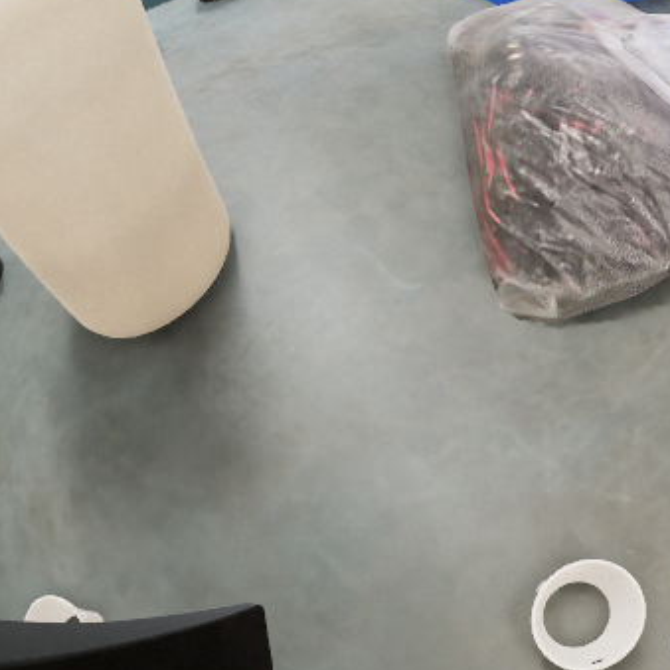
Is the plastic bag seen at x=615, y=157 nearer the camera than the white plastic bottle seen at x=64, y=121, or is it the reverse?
the white plastic bottle
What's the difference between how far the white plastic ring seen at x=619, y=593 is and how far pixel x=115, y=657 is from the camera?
0.098 m
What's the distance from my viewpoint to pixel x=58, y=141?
0.140 m
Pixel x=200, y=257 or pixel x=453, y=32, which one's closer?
pixel x=200, y=257
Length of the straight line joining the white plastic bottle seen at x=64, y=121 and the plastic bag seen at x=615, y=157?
0.219 m
